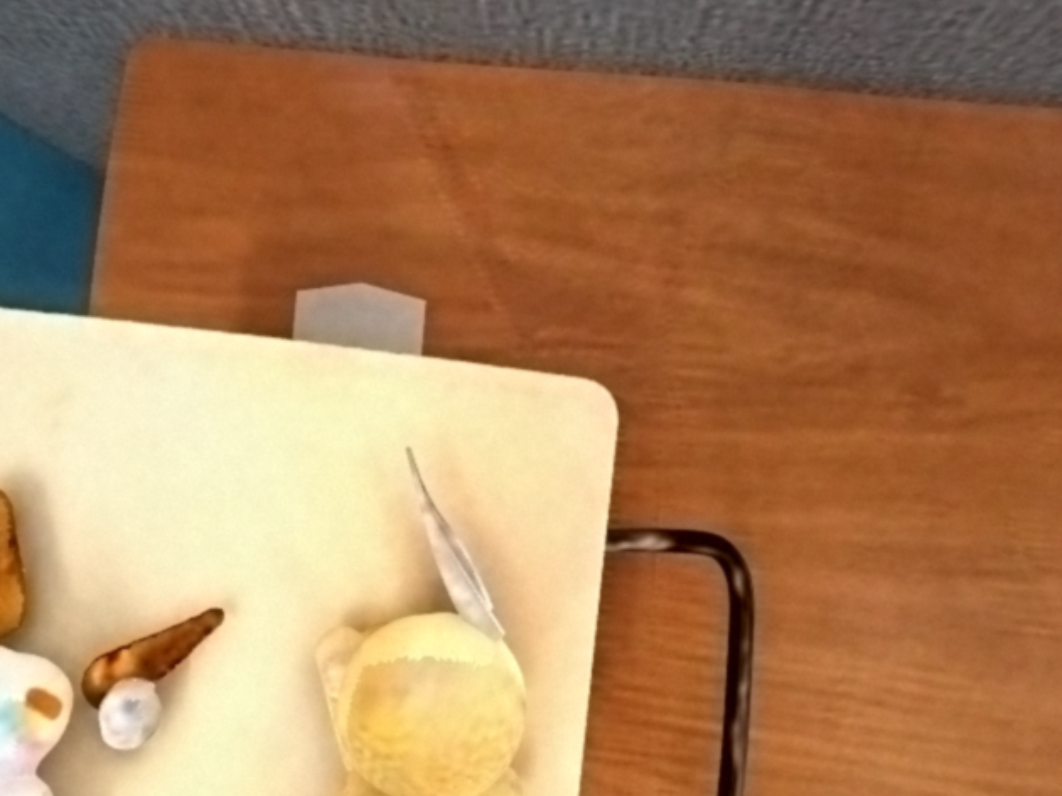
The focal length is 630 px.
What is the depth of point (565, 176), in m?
0.243
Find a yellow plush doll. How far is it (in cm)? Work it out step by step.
Location: (437, 717)
Edges: (337, 739), (514, 756)
Span in pixels = sqrt((514 - 337)^2 + (756 - 739)^2) = 178 px
Real span ≈ 2.9 cm
Distance = focal length * real span / span in pixels = 630 * 2.9 / 178 = 10.3 cm
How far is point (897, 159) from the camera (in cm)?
24.2
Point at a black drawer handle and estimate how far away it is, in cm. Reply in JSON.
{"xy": [725, 555], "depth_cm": 18.7}
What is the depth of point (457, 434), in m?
0.134
